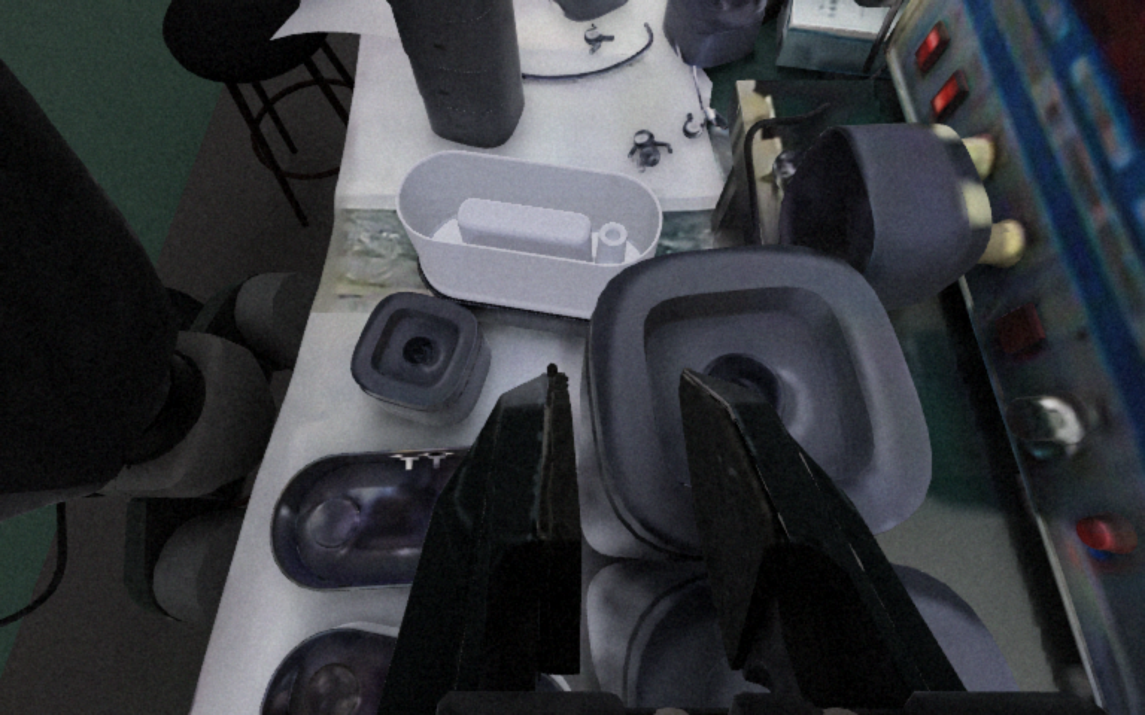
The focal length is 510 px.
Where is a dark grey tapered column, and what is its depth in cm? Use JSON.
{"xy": [494, 85], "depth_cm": 40.5}
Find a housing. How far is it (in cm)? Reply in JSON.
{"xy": [922, 185], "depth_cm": 21.4}
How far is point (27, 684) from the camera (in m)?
0.965
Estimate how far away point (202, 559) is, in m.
0.397
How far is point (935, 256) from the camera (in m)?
0.216
